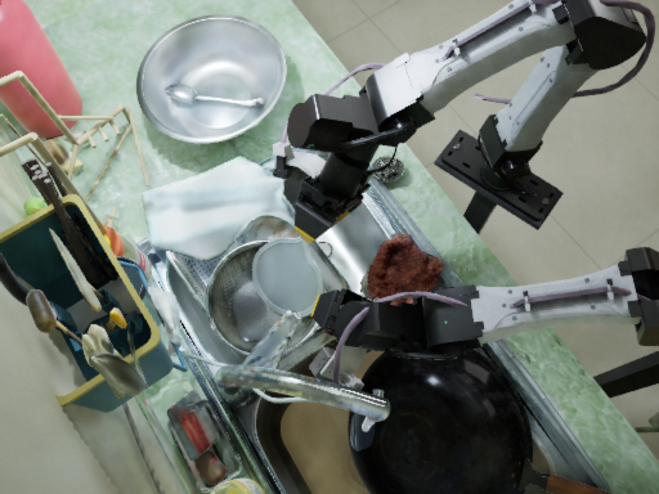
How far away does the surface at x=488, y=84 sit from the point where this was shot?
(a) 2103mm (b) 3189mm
a

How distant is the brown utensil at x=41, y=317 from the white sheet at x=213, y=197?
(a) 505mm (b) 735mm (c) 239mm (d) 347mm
a

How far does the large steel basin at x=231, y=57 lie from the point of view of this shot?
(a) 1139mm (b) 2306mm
a

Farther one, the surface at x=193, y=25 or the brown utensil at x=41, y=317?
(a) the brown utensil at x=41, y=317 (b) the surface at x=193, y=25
b

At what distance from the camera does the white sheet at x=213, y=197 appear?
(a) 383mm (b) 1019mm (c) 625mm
b

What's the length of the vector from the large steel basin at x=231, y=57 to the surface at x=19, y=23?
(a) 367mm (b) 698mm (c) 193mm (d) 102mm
a

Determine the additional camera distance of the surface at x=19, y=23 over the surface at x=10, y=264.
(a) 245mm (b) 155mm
a

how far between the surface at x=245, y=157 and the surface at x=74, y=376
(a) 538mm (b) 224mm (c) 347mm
a

